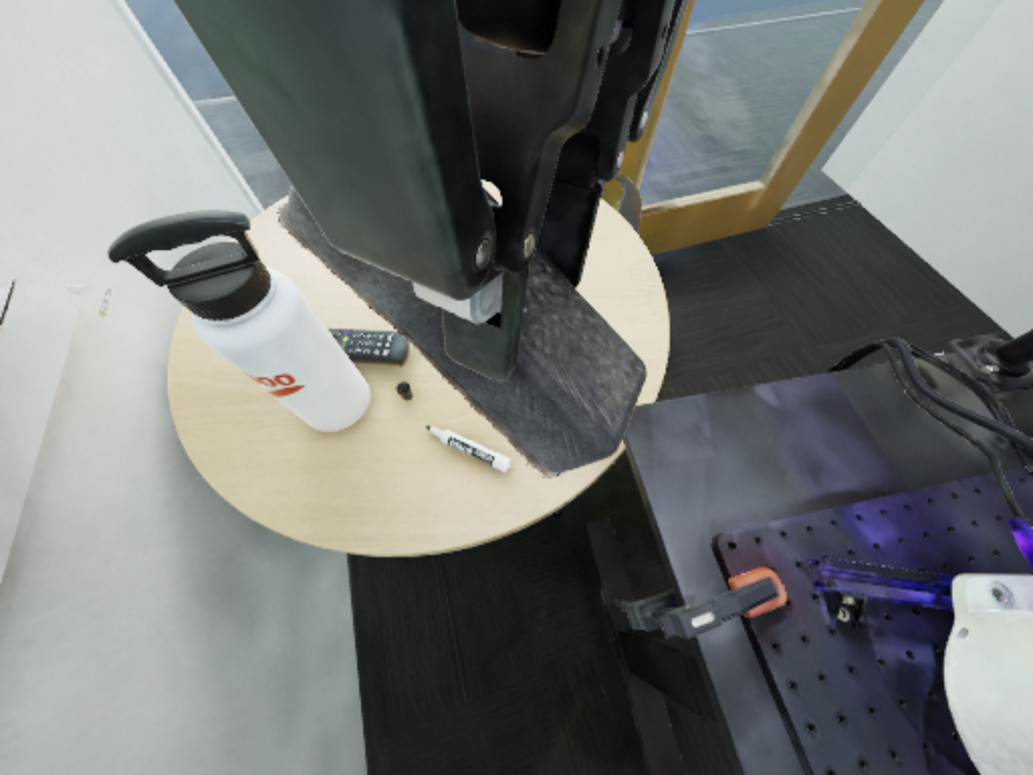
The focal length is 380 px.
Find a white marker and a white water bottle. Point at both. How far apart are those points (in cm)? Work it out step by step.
White marker: pixel (497, 463), depth ~ 45.3 cm
White water bottle: pixel (283, 323), depth ~ 33.0 cm
Gap in the image plane ~ 23.3 cm
Depth gap = 45.3 - 33.0 = 12.3 cm
Straight-line distance = sqrt(gap in the image plane**2 + depth gap**2) = sqrt(23.3**2 + 12.3**2) = 26.3 cm
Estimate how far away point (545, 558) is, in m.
1.03
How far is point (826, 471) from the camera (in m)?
0.38
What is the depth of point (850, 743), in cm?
27.4
